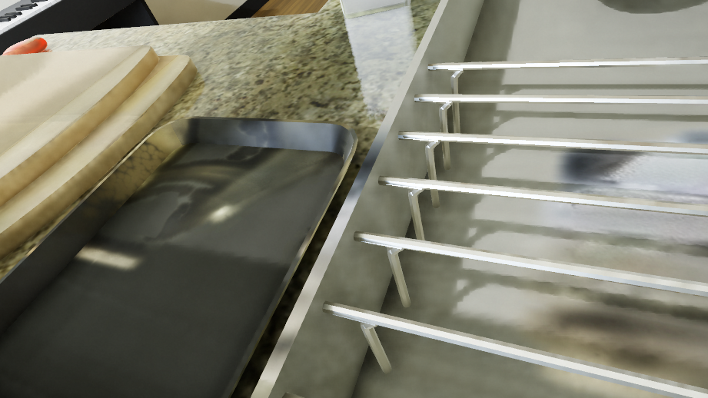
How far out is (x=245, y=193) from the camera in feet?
0.91

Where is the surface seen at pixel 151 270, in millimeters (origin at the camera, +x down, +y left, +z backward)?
(45, 125, -247)

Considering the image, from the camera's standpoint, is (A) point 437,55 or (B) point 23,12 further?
(B) point 23,12

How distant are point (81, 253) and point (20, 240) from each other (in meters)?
0.07

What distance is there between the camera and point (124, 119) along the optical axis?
369 millimetres

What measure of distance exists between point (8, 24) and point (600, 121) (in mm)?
1895

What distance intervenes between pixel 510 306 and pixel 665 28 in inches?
9.84

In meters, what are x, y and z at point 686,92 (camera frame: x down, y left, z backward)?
(-0.062, -0.195, -0.225)

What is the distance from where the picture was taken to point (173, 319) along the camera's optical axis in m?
0.22

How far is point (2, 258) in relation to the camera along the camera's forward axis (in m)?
0.30

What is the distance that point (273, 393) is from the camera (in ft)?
0.36

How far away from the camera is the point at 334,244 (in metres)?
0.14

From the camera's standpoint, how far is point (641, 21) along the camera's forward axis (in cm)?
28.4

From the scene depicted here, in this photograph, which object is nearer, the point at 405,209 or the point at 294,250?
the point at 405,209

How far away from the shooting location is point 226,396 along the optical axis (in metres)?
0.16

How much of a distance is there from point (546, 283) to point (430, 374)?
0.210 feet

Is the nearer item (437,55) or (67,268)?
(437,55)
